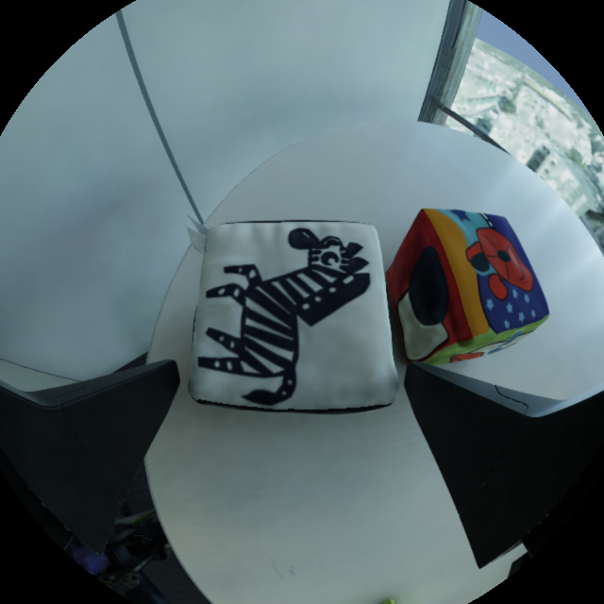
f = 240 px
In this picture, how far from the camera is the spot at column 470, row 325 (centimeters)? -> 8.4
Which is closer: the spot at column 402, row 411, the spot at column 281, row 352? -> spot at column 281, row 352
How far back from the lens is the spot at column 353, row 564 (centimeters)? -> 9.4
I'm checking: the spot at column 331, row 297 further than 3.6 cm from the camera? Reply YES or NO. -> YES
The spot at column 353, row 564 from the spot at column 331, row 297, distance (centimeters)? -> 19.7
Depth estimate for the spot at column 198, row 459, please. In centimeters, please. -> 12.8
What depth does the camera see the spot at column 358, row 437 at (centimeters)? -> 13.7
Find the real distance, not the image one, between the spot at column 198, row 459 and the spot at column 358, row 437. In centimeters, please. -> 11.1
